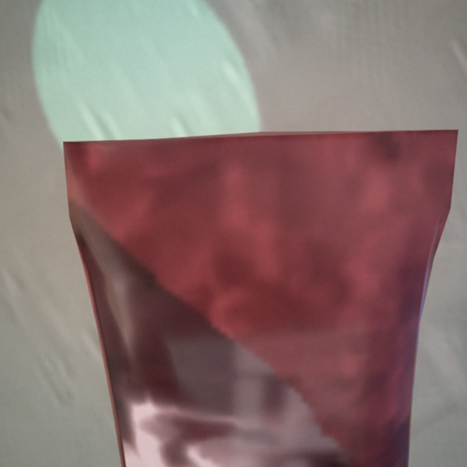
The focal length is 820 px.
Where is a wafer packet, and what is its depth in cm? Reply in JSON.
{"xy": [278, 338], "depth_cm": 8.3}
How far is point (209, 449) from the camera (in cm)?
8.8
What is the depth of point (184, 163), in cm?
7.7
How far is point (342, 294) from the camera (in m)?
0.082
